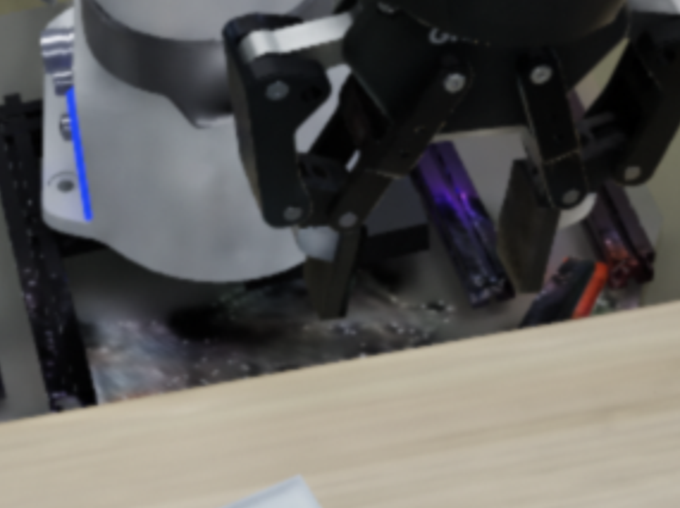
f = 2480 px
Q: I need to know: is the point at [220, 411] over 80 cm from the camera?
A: yes
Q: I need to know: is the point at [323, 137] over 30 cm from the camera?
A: yes
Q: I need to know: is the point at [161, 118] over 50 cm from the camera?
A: yes
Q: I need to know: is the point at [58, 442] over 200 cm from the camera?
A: no
